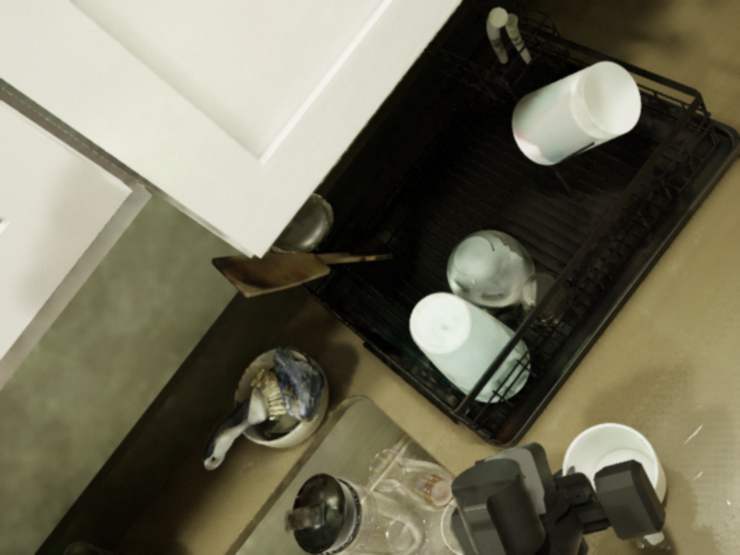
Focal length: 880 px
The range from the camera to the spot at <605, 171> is 105.8 cm.
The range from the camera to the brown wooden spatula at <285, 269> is 97.2 cm.
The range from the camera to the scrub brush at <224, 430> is 111.6 cm.
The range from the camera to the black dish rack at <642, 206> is 101.5 cm.
